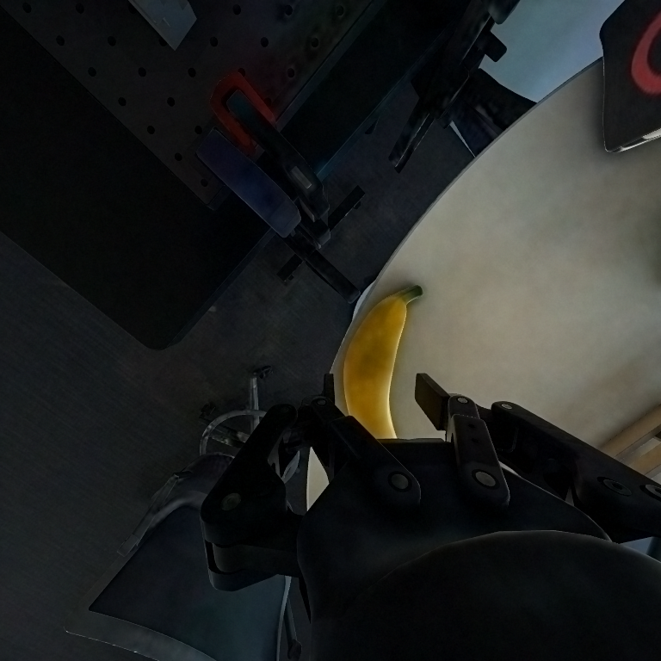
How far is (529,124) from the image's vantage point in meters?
0.169

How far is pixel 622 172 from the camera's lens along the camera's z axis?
177mm

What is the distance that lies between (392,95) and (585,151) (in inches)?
6.20

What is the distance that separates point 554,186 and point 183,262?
0.318 m

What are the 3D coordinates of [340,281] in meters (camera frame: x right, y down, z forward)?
(0.011, -0.053, 0.241)

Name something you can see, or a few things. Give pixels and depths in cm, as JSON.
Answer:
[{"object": "yellow banana", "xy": [373, 354], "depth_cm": 16.3}]

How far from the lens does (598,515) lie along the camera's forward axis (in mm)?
67

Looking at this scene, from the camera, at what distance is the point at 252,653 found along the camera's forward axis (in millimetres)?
490

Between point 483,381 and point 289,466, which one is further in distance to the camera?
point 483,381

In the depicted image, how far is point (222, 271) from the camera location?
20.5 centimetres

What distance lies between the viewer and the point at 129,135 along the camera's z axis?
0.181m

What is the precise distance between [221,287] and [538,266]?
0.927 ft

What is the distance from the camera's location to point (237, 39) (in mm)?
159

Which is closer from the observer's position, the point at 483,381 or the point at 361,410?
the point at 361,410

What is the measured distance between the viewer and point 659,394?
220mm

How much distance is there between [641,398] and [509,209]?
0.234 m

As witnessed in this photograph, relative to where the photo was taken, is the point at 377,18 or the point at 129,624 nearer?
the point at 377,18

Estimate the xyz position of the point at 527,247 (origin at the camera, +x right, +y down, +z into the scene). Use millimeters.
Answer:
(165, -70, 188)
